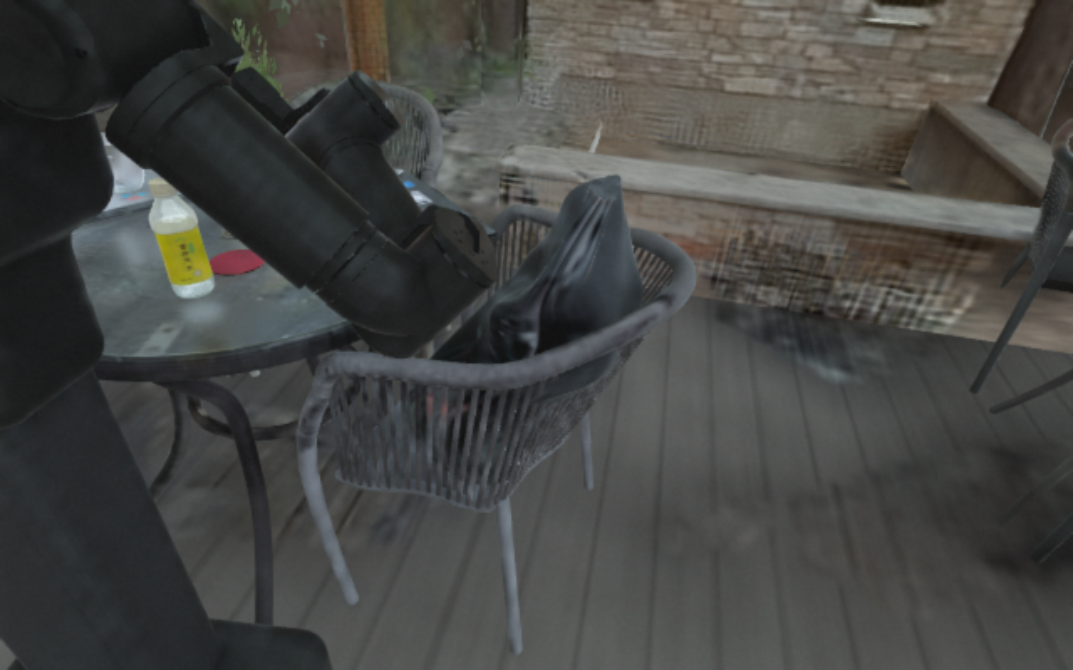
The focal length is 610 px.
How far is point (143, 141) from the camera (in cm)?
41.7
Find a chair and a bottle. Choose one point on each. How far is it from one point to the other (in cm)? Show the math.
Chair: at (413, 473), depth ~ 105.4 cm
Bottle: at (186, 252), depth ~ 85.2 cm
Gap across the image ~ 45.0 cm
Depth gap = 105.4 - 85.2 = 20.2 cm
Total distance = sqrt(gap across the image**2 + depth gap**2) = sqrt(45.0**2 + 20.2**2) = 49.3 cm
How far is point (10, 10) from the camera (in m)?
0.360
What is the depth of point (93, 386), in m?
0.640
